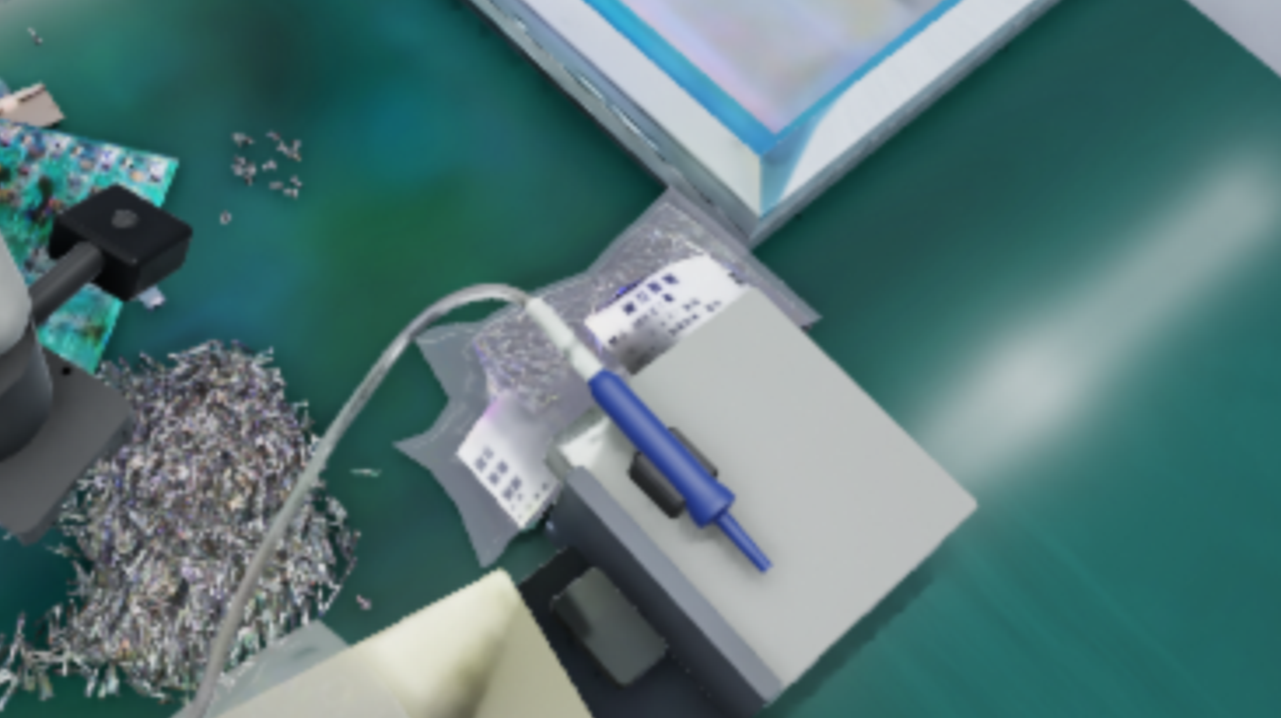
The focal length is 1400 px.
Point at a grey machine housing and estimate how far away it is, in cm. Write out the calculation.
Pixel: (743, 572)
Edge pixels: (539, 297), (860, 619)
Size in the image = √((860 - 539)² + (619 - 297)²) = 455 px
Real size ≈ 20.3 cm
Depth = focal length · real size / size in the image = 1400 · 20.3 / 455 = 62.5 cm
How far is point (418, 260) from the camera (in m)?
0.755
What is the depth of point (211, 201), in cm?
75.8
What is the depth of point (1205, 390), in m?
0.779
